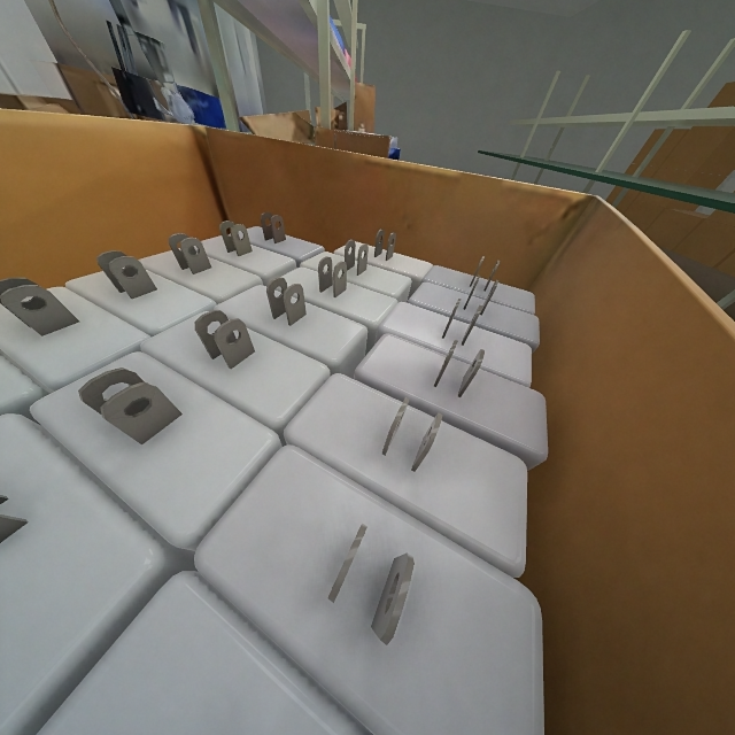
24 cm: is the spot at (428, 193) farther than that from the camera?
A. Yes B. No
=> B
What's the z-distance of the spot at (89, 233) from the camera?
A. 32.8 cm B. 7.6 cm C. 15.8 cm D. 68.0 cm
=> C
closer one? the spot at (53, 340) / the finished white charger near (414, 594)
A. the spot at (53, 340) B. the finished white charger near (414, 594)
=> B
